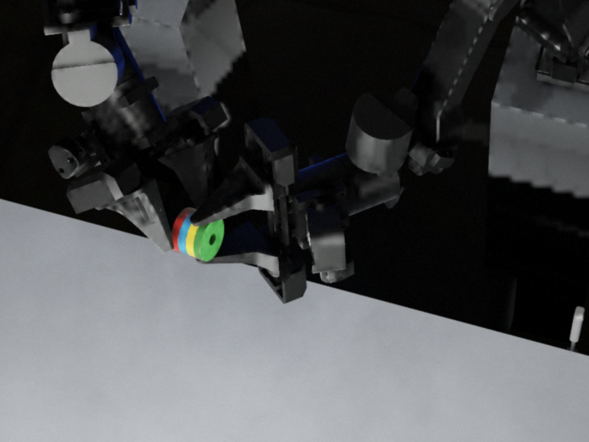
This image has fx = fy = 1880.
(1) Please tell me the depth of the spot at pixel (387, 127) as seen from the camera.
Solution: 5.6 feet
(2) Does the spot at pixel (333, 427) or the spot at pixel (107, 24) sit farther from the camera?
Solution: the spot at pixel (333, 427)
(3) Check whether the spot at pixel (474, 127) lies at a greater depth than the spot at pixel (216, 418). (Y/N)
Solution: Y
